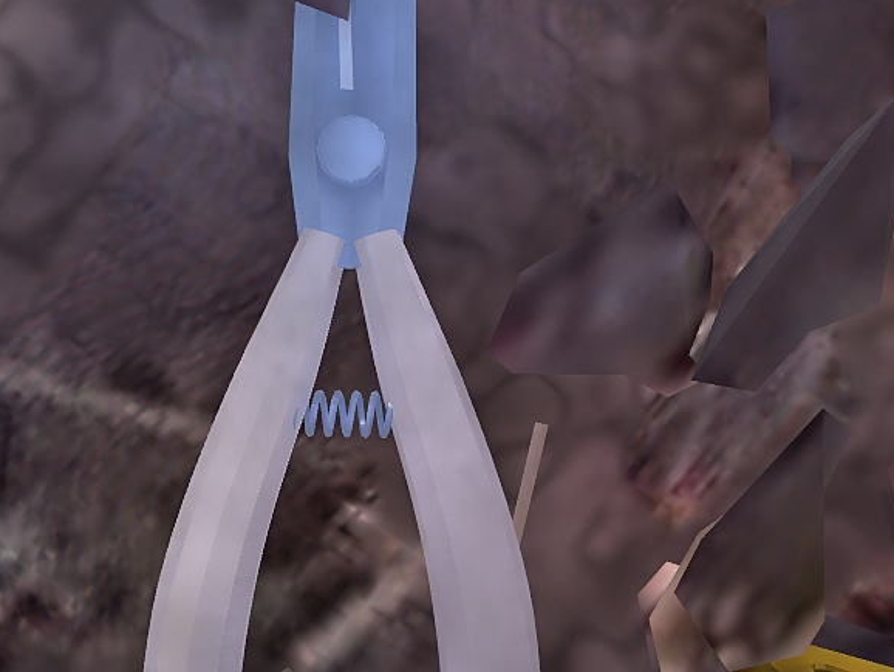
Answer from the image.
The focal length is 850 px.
Query: How far does the arm still need to advance before the fingertips are even with the spot at pixel (232, 538) (centimetres)? Digits only.
Result: 1.2
Query: What would it take, sideways and vertically, for the arm to point at the spot at pixel (232, 538) (centimetres)? Digits only. Positive means left and down.
Result: 1.3, -0.9
Query: Relative to the hand, does the spot at pixel (208, 648) fall on the left or right?
Result: left
Query: How far are the fingers' ends from the spot at pixel (342, 212) (centimetres)? Digits only.
Result: 5.3
Query: How far must I push the gripper forward so the fingertips line up with the spot at pixel (208, 648) (centimetres)? Digits only.
Result: 0.6
